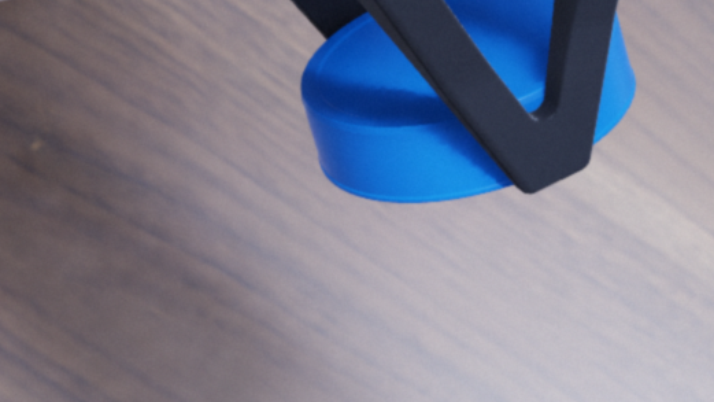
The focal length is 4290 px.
Question: From the camera, how far is the point at (65, 244) in meters? Roughly is fine.
Answer: Around 1.09 m

Question: Calculate the distance from the point at (200, 242) to the point at (607, 227). (Unit: meters) Roughly is fine.
Answer: Around 0.10 m

Question: 2 m — is the point at (677, 99) closer than that to the camera?
Answer: Yes

Question: Can you tell how far the point at (200, 242) is from the camera in meters? Roughly is fine.
Answer: Around 1.09 m

Question: Tell me the distance between the camera and the point at (607, 227). (Unit: meters) Roughly is fine.
Answer: Around 1.09 m

Question: Less than 0.47 m from the camera: is that where the point at (392, 376) is?
Answer: No

Question: Can you measure the point at (677, 99) to the point at (65, 244) in meters? Roughly is fine.
Answer: Around 0.16 m

